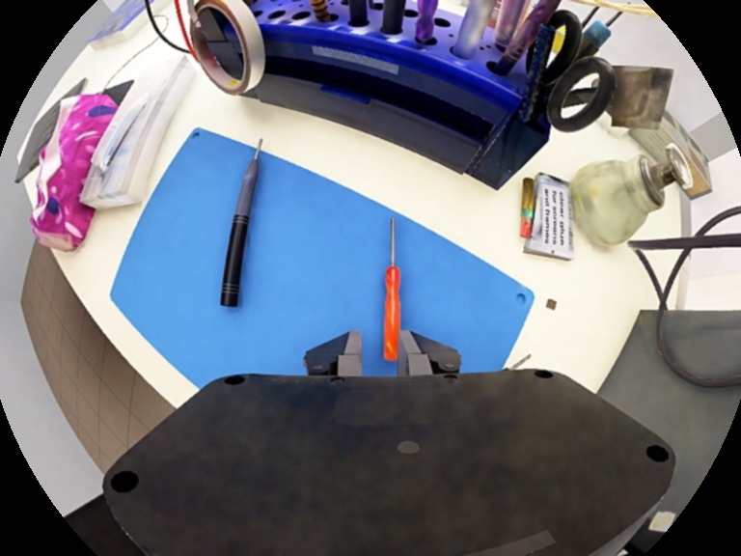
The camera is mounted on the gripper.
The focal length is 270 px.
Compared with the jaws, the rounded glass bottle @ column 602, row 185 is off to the right.
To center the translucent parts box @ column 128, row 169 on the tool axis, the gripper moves 224 millimeters left and 139 millimeters up.
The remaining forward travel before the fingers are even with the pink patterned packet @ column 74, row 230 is 28 millimeters.
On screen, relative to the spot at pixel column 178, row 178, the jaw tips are lower.
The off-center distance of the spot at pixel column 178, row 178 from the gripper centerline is 178 millimeters left.
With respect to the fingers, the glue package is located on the right.
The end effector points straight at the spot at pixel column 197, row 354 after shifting 138 millimeters left and 19 millimeters down.
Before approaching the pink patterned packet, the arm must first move 336 millimeters left and 94 millimeters up.
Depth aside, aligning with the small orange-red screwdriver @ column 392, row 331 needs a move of 8 millimeters right and 8 millimeters up.
